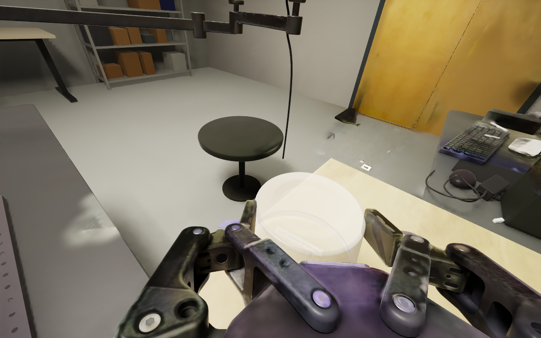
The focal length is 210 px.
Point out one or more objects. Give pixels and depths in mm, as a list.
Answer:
- keyboard (465,150): 807 mm

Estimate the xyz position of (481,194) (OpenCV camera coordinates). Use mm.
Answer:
(625, 76, 622)

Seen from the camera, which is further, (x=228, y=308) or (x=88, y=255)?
(x=88, y=255)

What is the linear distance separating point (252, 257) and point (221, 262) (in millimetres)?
28

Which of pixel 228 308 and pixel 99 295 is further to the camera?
pixel 99 295

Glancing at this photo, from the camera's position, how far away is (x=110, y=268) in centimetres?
35.3

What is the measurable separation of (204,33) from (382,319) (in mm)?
731

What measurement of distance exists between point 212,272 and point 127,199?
158.2 cm

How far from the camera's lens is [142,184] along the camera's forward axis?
5.232 ft

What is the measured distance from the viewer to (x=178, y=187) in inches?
62.73

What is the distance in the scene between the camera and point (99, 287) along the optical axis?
329 mm

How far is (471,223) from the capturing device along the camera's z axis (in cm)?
27.9

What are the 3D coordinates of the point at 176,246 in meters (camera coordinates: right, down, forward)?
(-0.041, 0.034, 0.092)

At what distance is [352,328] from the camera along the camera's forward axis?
0.207 ft

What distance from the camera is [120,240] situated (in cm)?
39.5

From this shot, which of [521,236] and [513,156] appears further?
[513,156]

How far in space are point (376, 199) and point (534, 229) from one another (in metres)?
0.536

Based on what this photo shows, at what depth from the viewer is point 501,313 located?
0.085 meters
